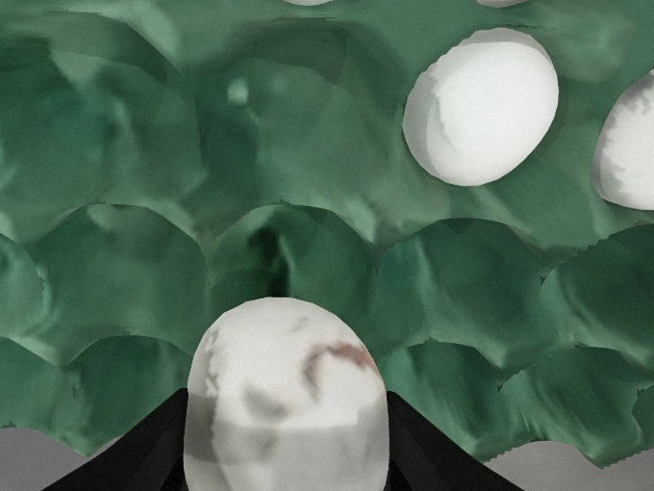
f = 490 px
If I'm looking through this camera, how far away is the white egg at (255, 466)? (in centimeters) ~8.5 centimeters
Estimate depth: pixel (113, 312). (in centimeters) ~16.2 centimeters
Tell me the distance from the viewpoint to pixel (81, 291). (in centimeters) ~15.8 centimeters
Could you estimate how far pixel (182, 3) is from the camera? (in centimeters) ~10.7 centimeters
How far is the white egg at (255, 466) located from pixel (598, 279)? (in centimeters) ~15.9 centimeters
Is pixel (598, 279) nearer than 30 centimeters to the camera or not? yes
